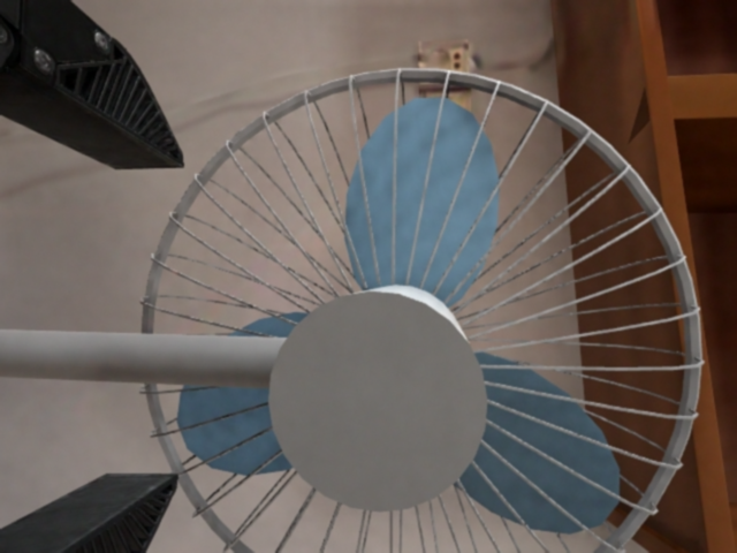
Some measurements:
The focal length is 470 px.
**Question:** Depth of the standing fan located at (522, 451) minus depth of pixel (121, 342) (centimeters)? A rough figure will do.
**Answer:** About 5 cm.

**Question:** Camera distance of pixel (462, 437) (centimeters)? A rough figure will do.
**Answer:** About 20 cm.

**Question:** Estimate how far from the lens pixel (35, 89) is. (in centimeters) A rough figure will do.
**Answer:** About 11 cm.

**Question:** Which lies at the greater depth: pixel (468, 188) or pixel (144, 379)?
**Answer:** Pixel (468, 188).

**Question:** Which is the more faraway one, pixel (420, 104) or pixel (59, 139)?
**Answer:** Pixel (420, 104).

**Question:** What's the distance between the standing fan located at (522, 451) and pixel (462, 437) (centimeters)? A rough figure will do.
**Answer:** About 17 cm.

